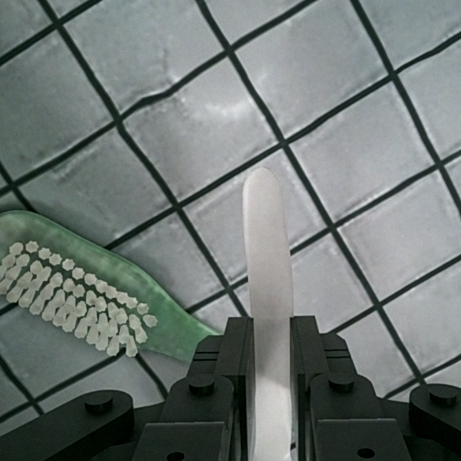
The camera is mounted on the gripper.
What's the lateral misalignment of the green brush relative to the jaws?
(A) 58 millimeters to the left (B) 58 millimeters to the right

A

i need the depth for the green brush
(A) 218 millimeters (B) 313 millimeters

A

